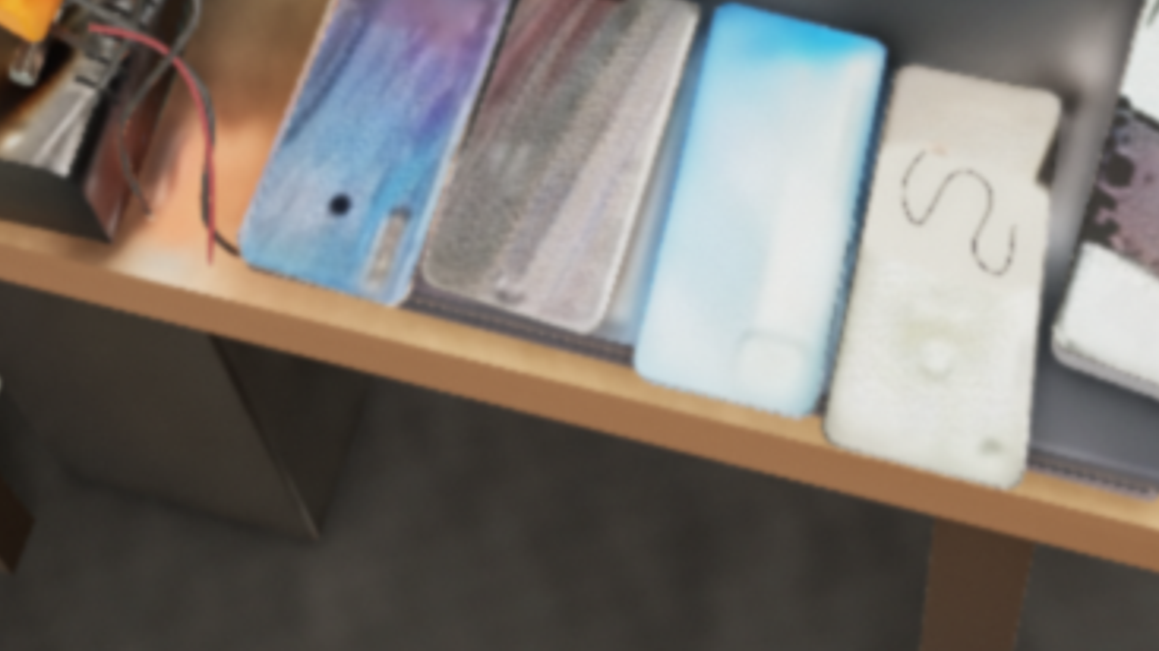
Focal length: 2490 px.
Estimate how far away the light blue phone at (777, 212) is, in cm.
102.8
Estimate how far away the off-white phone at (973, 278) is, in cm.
98.8
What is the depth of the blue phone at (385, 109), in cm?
117.2
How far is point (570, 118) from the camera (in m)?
1.094
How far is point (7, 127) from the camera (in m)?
1.092
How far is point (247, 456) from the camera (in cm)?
169.6
